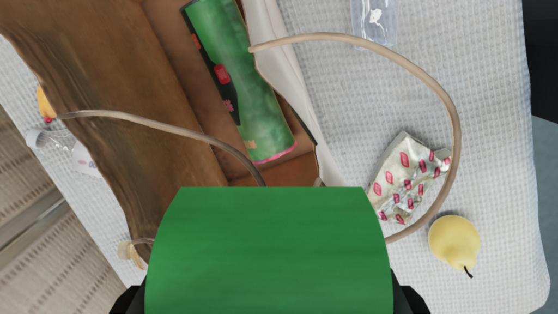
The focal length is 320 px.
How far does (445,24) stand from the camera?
16.61 inches

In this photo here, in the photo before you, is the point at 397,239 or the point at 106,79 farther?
the point at 106,79

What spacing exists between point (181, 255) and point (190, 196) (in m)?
0.024

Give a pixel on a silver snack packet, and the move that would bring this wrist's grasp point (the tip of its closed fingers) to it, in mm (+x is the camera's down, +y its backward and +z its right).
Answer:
(394,183), offset (-4, -370, 174)

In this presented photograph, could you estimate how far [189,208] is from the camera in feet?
0.317

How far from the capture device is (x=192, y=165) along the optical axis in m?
0.365

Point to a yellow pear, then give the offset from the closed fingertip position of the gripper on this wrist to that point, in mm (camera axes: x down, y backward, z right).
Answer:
[463, 239], offset (78, -372, 278)

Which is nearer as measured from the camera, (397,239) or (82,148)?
(397,239)

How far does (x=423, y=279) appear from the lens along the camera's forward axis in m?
0.583

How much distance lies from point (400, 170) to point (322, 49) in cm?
20.4

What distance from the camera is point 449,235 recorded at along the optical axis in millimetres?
486

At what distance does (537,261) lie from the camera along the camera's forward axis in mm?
568

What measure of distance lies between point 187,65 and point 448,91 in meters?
0.368

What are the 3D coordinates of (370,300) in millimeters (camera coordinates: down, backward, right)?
(36, -80, 23)

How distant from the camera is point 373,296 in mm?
80

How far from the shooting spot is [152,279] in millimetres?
81

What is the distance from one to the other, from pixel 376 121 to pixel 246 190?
0.401 meters

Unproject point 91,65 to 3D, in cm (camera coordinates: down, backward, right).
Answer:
(-6.7, -23.5, -13.8)

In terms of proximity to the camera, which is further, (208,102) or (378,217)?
(378,217)
